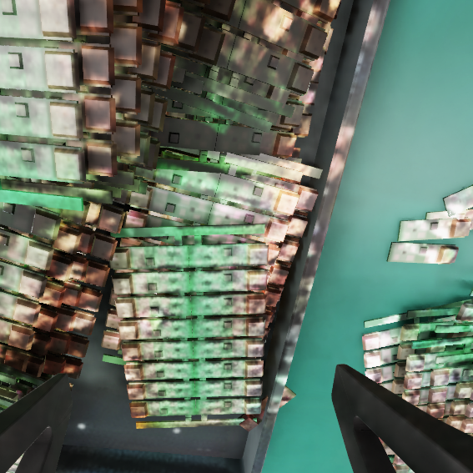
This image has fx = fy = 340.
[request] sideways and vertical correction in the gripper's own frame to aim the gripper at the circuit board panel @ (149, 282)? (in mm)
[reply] 22 left; 14 up
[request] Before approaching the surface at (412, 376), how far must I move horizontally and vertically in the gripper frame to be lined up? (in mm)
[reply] 108 right; 45 down
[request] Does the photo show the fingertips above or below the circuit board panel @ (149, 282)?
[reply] below
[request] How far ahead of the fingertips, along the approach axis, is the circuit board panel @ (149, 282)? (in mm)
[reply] 43
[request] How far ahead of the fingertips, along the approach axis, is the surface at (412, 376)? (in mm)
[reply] 50
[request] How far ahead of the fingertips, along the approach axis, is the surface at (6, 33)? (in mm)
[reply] 11
